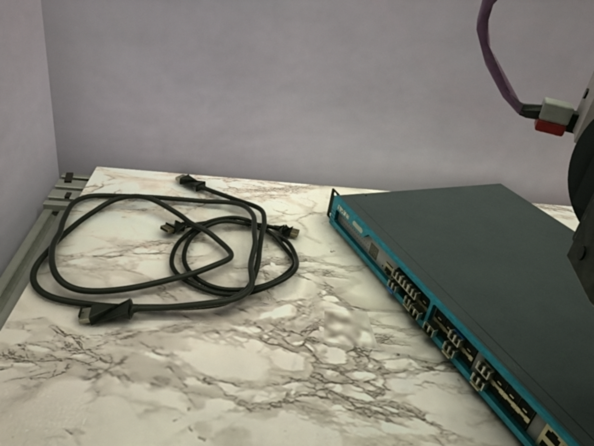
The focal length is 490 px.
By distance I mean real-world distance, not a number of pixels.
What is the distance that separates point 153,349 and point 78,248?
0.173 m

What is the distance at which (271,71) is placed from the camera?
65.9cm

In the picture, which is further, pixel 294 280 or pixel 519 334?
pixel 294 280

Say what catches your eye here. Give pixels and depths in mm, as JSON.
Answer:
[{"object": "long tangled black cable", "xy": [127, 307], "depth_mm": 442}]

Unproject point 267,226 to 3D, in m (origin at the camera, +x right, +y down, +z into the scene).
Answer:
(-0.037, 0.004, 0.613)

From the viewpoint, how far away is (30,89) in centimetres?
57.8

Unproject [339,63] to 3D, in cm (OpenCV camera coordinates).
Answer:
(5.7, -21.4, 66.4)

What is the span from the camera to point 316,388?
1.370 feet

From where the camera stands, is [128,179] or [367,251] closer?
[367,251]

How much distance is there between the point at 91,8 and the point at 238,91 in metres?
0.201

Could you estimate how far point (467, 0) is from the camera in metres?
0.640

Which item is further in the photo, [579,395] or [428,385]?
[428,385]

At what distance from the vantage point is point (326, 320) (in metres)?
0.493

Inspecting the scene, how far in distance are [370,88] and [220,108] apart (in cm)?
21.0

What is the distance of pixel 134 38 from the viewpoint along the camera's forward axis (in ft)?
2.027

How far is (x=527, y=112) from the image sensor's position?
11.51 inches

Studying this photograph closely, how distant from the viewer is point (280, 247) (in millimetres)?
593

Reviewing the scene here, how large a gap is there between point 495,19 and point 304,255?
407 mm
